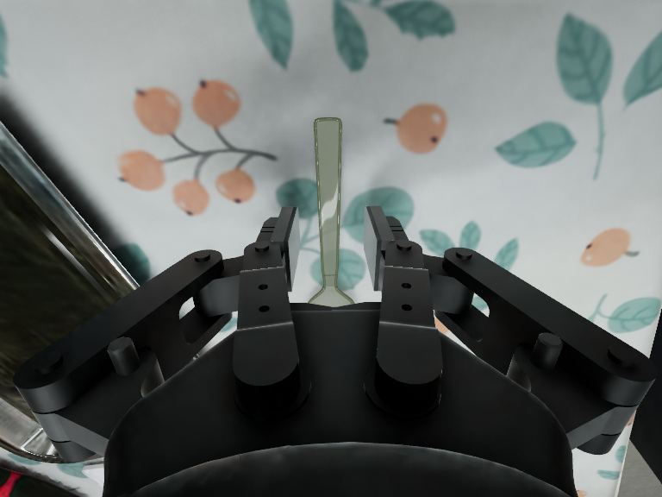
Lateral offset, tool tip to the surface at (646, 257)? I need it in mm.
right by 174 mm
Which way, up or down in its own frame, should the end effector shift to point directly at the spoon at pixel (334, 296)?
down
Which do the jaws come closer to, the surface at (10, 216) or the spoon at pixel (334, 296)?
the spoon at pixel (334, 296)
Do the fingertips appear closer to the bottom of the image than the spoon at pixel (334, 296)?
no
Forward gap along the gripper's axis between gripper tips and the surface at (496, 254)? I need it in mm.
approximately 23 mm
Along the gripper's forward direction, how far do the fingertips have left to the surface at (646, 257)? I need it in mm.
approximately 24 mm
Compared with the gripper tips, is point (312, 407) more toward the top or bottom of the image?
bottom
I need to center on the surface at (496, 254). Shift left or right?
right
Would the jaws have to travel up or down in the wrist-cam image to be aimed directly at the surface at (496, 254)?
down
